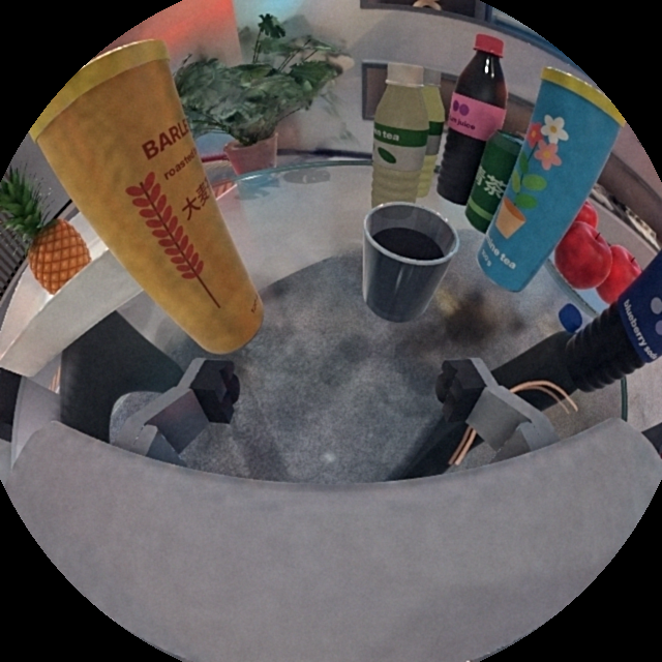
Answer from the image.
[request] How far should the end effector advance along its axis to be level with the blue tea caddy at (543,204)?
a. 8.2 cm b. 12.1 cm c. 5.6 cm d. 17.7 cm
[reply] a. 8.2 cm
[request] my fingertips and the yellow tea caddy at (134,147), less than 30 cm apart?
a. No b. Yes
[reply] b. Yes
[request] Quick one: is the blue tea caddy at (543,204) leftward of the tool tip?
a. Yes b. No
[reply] b. No
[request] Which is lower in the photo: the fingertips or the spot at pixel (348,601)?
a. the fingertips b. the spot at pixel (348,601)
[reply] b. the spot at pixel (348,601)
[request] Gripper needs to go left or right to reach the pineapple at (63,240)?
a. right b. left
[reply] b. left
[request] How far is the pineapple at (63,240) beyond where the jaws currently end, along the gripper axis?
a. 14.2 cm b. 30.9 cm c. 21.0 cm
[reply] a. 14.2 cm
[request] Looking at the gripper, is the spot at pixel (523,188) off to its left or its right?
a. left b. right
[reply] b. right
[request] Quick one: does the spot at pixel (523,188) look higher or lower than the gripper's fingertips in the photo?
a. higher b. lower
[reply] a. higher
